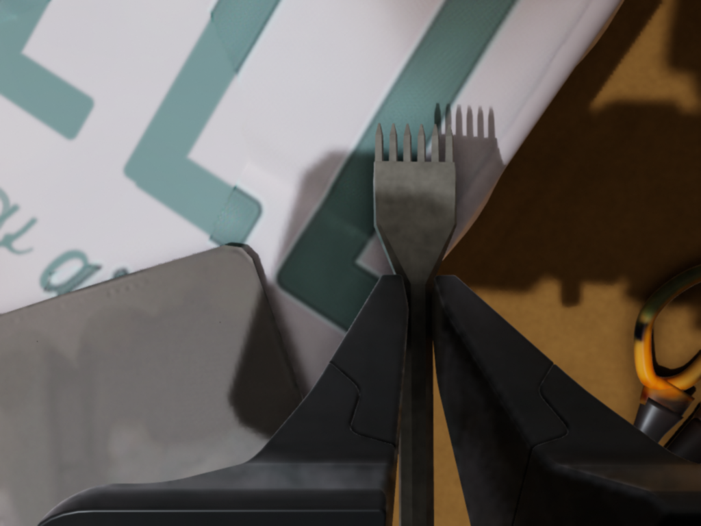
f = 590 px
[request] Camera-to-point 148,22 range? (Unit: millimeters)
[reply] about 159 mm
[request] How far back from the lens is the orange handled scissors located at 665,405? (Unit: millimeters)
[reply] about 210 mm
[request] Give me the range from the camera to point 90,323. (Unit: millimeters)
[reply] about 157 mm
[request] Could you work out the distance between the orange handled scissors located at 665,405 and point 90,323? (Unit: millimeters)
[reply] about 191 mm
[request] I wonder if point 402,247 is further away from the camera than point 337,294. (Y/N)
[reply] N
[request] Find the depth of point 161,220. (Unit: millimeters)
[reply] about 157 mm
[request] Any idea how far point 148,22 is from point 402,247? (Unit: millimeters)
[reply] about 98 mm
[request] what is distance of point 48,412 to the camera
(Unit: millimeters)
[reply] about 159 mm
